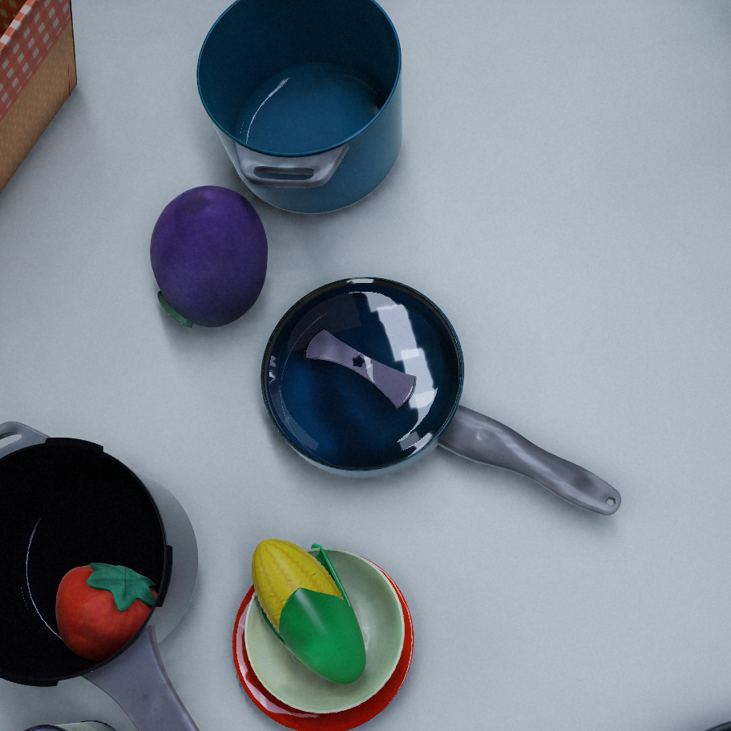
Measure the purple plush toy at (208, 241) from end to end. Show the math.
True size ~ 7.9 cm
Opposite edges: (208, 185), (208, 326)
Size in pixels = 326 - 185 = 141 px
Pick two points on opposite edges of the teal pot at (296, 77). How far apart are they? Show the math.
True size ~ 11.3 cm
Opposite edges: (203, 107), (402, 107)
Size in pixels = 402 - 203 = 199 px
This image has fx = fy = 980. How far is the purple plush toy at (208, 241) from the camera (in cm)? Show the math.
Distance = focal length * true size / size in pixels = 980 * 7.9 / 141 = 54.9 cm
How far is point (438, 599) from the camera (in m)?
0.532
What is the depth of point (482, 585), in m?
0.532
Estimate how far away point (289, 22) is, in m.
0.583
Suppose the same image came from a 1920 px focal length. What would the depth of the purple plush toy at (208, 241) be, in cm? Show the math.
Distance = focal length * true size / size in pixels = 1920 * 7.9 / 141 = 107.6 cm
